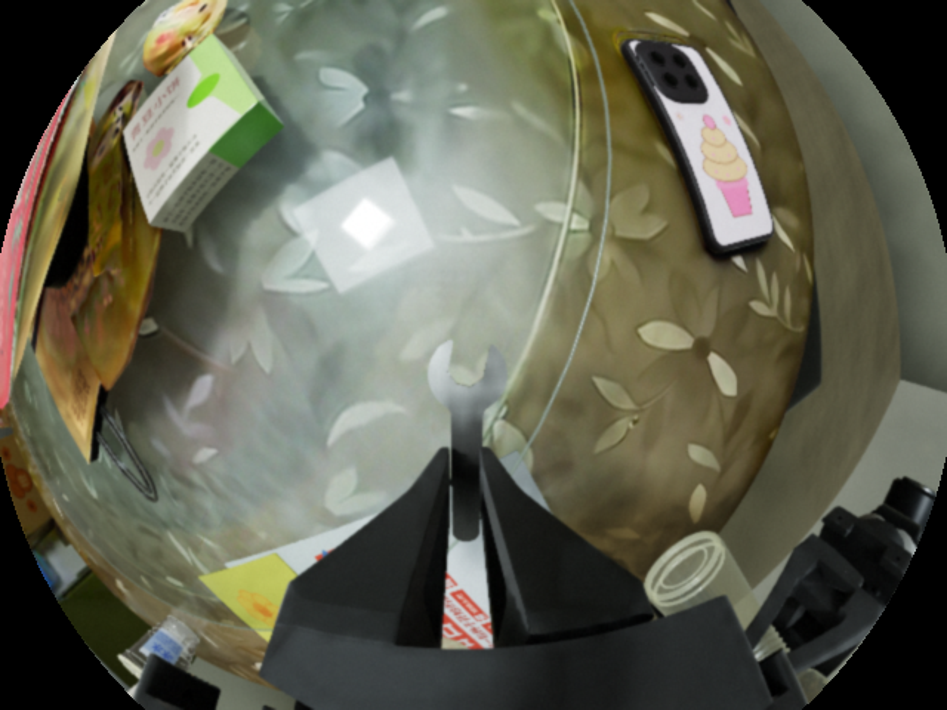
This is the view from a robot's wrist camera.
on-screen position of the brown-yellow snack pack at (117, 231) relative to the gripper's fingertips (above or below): Above.
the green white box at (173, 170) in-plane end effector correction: Left 15 cm, up 12 cm.
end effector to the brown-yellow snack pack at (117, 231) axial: 6 cm.
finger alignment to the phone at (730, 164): Right 18 cm, up 14 cm.
